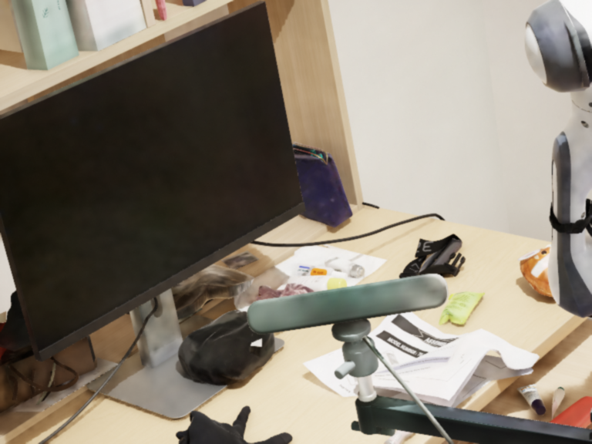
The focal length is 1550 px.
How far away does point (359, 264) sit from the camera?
2620mm

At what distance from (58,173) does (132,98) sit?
0.522ft

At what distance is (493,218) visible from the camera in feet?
11.84

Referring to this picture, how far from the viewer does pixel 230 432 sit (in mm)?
2132

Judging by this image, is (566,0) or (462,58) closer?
(566,0)

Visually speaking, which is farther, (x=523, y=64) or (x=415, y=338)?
(x=523, y=64)

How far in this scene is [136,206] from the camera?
7.285 ft

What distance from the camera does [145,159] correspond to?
2.22 meters

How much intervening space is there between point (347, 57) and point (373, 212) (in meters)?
0.44

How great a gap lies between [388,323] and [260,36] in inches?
18.88

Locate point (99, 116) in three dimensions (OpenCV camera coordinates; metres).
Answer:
(-0.272, -0.146, 2.145)

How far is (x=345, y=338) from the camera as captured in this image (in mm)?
1345

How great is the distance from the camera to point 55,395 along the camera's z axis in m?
2.36

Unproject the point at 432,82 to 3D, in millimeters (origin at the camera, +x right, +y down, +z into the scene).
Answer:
(294, -300, 3342)

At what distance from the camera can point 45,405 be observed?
233.5 cm

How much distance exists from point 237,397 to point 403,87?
116.0 cm

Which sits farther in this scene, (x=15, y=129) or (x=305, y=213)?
(x=305, y=213)

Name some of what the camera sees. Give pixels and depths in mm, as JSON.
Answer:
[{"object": "black computer monitor", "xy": [108, 176], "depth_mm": 2174}, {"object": "light green box", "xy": [58, 42], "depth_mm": 2271}]
